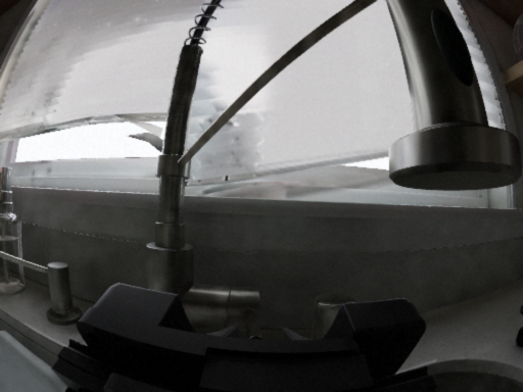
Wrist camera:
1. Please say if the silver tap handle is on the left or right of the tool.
Left
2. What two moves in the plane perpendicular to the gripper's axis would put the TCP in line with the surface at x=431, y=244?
Right 25.5 centimeters / down 2.6 centimeters
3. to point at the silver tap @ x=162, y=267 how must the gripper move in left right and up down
Left 8.7 centimeters / up 1.5 centimeters
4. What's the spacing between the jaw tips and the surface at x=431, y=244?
30.0 centimeters
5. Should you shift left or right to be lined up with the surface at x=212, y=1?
Left
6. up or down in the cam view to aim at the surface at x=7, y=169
Up
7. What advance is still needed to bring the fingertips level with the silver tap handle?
4.0 centimeters
